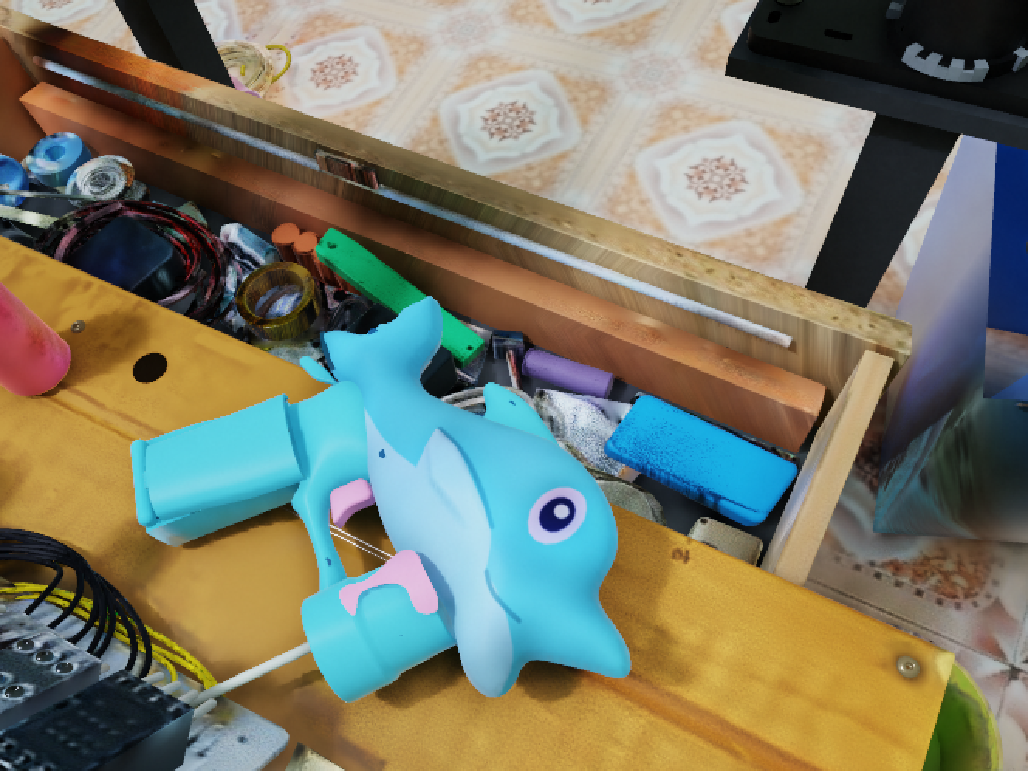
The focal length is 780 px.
Question: How far back from the lens is the round beige coil seen at [243, 47] (cm)? Return JSON.
Answer: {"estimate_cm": 163.2}

Question: How far back from the lens is the blue toy dolphin (cm)? Return JSON.
Answer: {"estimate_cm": 27.2}

Question: How far back from the lens is the blue power bank (cm)? Return JSON.
Answer: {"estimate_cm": 45.2}

Question: need width of the blue power bank
(Unit: cm) Return JSON.
Answer: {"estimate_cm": 4.6}

Question: Give an estimate of the distance between the blue toy dolphin seen at [503, 527] and the blue power bank seen at [681, 457]. (Unit: cm) Return JSON.
Answer: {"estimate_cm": 21.0}

Question: Let me know the length of the blue power bank. (Unit: cm) Return JSON.
Answer: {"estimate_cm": 10.0}

